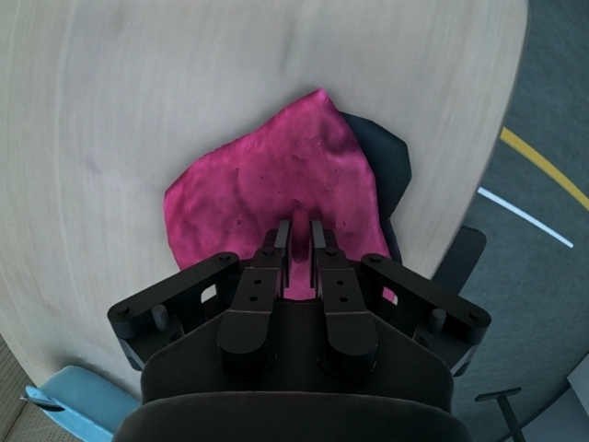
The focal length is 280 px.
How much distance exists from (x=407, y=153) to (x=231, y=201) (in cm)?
11.3

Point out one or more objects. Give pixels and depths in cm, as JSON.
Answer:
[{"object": "ladle", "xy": [55, 408], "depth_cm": 22.7}]

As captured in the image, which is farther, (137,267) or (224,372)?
(137,267)

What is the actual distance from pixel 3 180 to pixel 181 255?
256 mm

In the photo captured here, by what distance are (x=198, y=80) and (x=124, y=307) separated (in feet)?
0.457

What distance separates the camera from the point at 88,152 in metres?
0.173

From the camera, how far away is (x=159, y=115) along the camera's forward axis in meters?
0.162

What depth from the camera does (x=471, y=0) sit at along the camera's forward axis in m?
0.117

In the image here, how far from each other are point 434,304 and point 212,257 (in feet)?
0.288

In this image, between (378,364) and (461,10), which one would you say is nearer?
(378,364)

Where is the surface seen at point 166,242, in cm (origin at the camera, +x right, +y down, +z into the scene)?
(-10.2, 1.7, 20.5)

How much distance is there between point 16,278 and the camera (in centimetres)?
24.8

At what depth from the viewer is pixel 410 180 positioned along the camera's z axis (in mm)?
172

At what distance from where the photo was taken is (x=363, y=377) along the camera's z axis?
58 mm

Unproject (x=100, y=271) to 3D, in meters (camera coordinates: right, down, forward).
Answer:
(-0.190, 0.049, 0.224)

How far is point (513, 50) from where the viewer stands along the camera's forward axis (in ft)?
0.418

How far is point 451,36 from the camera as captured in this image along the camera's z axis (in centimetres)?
13.1

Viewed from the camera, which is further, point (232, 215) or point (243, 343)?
point (232, 215)
